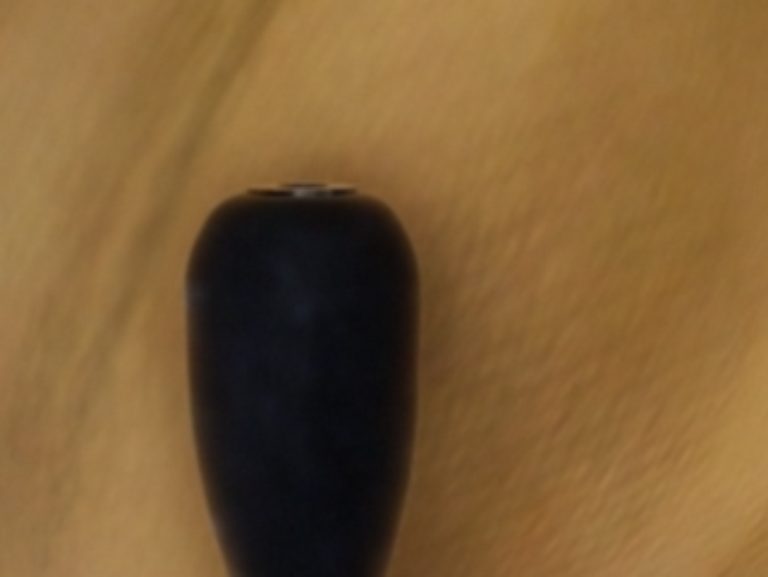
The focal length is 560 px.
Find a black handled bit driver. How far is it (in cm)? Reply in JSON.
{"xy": [288, 427], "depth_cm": 5.7}
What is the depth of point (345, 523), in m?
0.063
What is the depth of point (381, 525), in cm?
6.7
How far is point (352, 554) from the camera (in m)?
0.065
